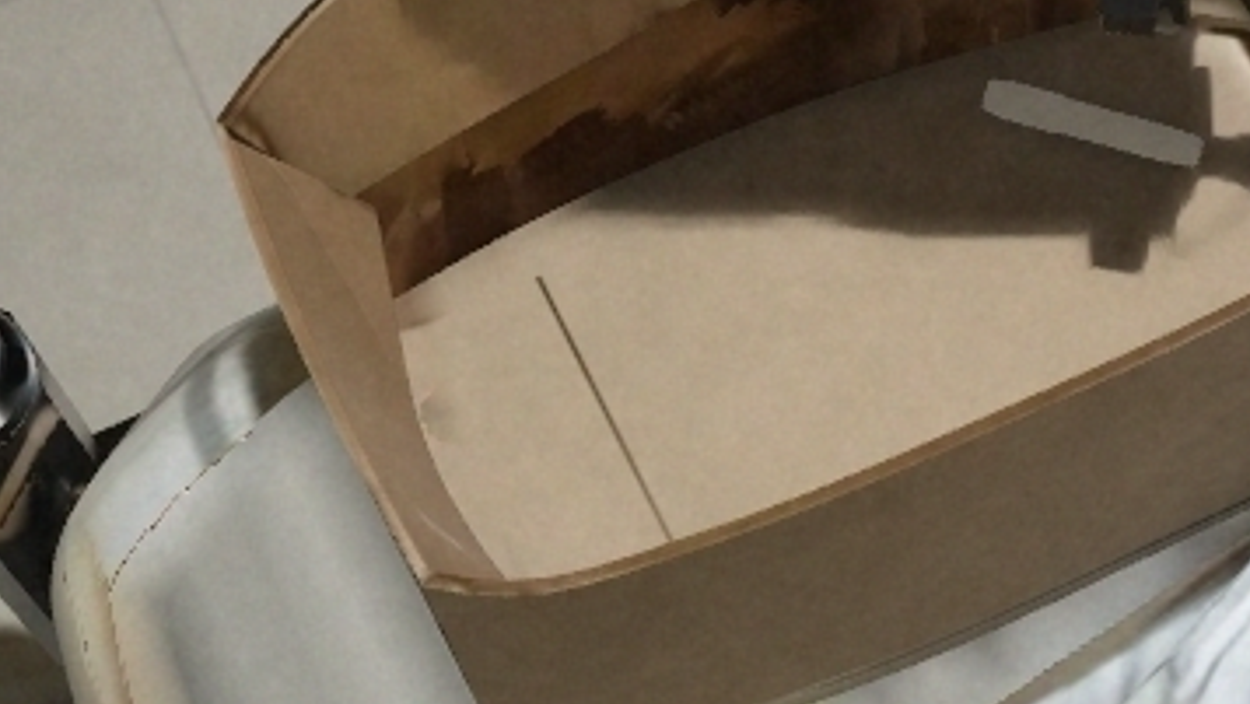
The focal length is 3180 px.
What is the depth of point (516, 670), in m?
1.383
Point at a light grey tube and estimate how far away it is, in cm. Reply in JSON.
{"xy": [1108, 124], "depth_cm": 166.1}
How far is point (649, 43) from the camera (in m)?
1.594
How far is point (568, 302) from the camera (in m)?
1.634
